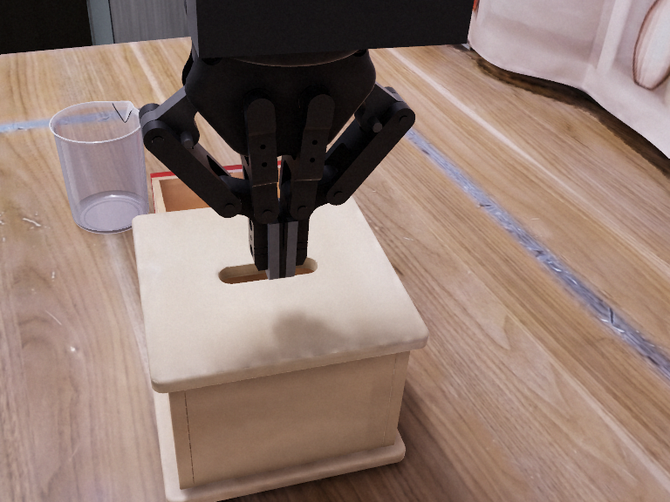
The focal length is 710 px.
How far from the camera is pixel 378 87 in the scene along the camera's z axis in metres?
0.325

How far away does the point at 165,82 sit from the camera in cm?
88.7

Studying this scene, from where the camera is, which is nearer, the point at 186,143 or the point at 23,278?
the point at 186,143

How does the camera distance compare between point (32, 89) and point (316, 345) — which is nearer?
point (316, 345)

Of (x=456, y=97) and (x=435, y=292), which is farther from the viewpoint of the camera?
(x=456, y=97)

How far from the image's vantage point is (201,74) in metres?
0.291

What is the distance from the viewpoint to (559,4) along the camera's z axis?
33.26 inches

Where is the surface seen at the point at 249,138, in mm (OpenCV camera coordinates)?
(-37, -49, 307)

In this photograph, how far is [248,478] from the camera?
0.426m

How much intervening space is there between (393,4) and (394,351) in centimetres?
20.8

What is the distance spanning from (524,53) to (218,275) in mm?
630

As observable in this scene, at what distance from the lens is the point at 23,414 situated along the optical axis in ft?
1.531

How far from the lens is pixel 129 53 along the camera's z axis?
95.3cm

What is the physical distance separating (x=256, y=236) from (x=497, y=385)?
0.246 metres

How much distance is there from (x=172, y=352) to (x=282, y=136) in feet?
0.422

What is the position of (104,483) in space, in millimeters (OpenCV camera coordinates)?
(-139, 140, 429)

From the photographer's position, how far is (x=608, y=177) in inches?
29.98
